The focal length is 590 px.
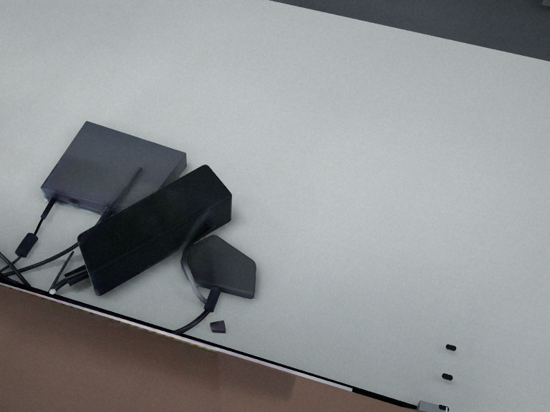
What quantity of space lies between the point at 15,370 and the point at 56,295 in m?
0.11

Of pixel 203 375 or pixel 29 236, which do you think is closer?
pixel 203 375

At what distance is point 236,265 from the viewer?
0.76 m

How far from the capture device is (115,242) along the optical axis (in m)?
0.72

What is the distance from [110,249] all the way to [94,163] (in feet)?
0.59

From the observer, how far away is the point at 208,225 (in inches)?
31.18

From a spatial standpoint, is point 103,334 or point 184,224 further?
point 184,224

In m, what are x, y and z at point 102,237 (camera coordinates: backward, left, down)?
(-0.728, 0.212, 0.039)

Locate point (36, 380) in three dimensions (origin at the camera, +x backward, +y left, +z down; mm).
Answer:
(-648, 261, 192)

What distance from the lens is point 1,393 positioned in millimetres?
636

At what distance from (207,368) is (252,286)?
0.392 feet

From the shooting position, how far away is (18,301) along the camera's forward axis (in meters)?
0.71

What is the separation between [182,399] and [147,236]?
203mm

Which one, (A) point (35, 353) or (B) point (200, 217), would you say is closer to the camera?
(A) point (35, 353)

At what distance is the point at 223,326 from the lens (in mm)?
710

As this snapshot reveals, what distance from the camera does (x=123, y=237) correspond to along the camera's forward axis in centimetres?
73.0

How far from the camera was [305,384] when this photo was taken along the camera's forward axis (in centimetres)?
66.4
